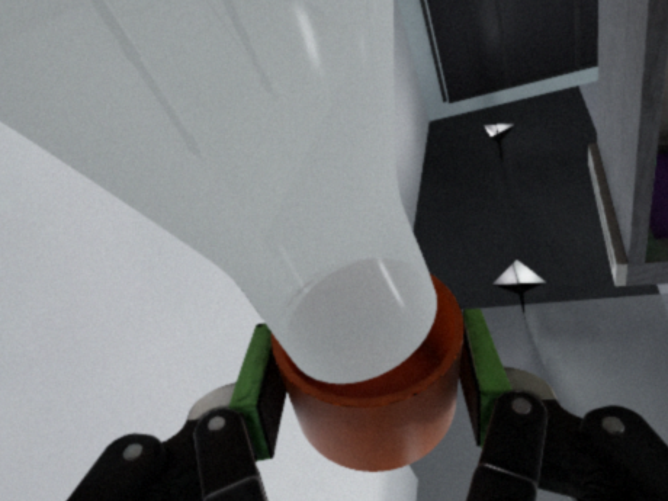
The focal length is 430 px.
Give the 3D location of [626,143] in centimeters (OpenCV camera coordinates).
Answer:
(15.0, -5.5, 21.4)

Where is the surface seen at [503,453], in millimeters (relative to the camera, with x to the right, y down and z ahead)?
(36, 43, 88)

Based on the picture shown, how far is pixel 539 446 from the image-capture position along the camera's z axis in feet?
0.292

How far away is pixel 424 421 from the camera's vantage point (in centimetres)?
11.8

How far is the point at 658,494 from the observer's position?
0.252 ft

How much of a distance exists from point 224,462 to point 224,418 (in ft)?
0.042

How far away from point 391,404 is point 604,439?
0.156ft

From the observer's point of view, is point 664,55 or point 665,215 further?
point 665,215

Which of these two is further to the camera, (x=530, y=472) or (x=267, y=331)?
(x=267, y=331)

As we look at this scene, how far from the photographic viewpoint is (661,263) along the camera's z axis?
0.752ft

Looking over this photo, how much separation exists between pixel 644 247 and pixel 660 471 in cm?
18.4

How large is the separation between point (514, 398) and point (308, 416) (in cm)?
5.6

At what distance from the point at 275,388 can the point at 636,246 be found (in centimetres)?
21.1

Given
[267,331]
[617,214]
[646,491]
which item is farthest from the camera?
[617,214]

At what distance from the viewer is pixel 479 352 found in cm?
12.0

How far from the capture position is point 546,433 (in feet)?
0.320

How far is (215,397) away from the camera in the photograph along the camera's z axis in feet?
0.402

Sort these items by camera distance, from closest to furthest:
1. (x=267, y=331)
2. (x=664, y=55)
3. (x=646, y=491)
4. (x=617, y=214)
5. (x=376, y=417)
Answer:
(x=646, y=491) → (x=376, y=417) → (x=267, y=331) → (x=664, y=55) → (x=617, y=214)

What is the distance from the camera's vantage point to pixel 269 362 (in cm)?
12.8

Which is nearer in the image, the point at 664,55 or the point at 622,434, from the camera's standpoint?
the point at 622,434

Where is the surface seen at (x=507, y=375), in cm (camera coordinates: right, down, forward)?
(4.8, 3.4, 11.4)

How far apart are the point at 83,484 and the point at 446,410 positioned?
9.3 centimetres

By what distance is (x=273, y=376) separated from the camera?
13.1 centimetres
